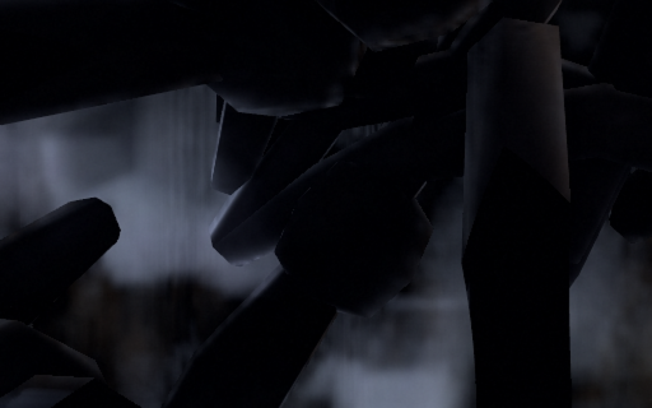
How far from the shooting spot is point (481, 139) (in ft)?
0.060

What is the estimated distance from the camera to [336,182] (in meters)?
0.025

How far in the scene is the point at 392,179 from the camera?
0.026 meters

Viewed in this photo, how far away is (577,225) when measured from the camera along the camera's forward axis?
0.085ft

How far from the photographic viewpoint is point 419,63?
26 mm

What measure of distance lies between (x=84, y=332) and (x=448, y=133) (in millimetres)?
24

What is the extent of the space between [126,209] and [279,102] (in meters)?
0.013

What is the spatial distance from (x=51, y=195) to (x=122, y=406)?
0.057 ft

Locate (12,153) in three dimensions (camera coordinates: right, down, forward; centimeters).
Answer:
(-2.0, -0.3, 3.1)

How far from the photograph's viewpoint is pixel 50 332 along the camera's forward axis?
0.095 feet

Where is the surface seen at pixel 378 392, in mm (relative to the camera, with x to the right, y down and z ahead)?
(3, 12, 31)

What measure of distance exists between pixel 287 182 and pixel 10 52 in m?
0.015

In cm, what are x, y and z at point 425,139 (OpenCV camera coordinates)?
(0.5, -0.3, 2.5)

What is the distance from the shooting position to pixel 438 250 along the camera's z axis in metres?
0.031

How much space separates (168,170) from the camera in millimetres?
31

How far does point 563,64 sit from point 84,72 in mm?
23

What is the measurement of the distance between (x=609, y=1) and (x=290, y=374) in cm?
3.0

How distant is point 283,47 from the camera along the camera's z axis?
0.063 ft
